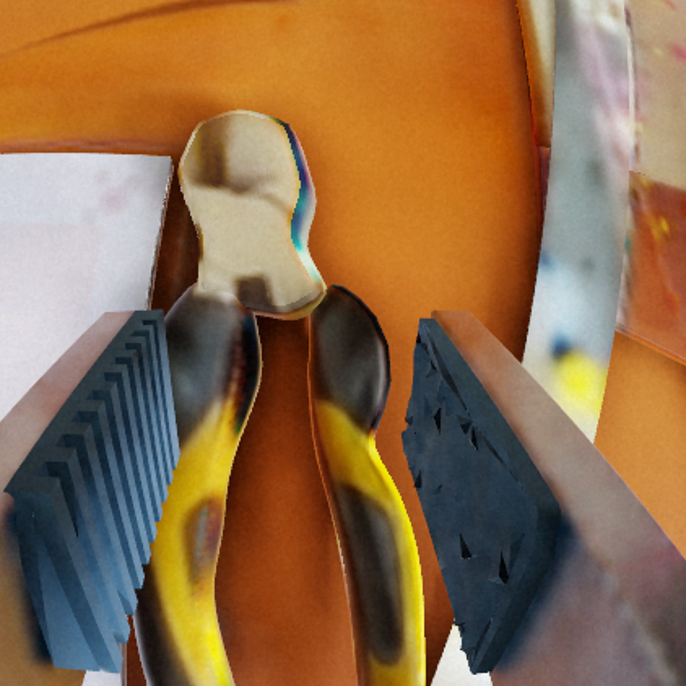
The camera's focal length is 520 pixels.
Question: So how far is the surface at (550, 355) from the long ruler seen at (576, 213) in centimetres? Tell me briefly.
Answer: It's about 3.7 centimeters.

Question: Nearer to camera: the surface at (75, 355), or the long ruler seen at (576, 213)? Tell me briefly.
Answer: The surface at (75, 355) is closer.

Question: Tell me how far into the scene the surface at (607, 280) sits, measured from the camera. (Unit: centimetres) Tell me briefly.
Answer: I'd say 12.1 centimeters.

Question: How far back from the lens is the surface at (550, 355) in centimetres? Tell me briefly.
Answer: I'd estimate 11.8 centimeters.

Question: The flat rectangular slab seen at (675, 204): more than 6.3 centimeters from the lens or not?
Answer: Yes.

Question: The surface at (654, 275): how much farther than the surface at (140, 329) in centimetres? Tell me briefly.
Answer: About 6.2 centimeters.

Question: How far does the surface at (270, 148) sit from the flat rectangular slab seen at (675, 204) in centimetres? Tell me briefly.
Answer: Estimated: 11.2 centimeters.

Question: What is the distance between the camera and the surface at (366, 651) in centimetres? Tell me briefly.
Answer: Roughly 10.0 centimeters.

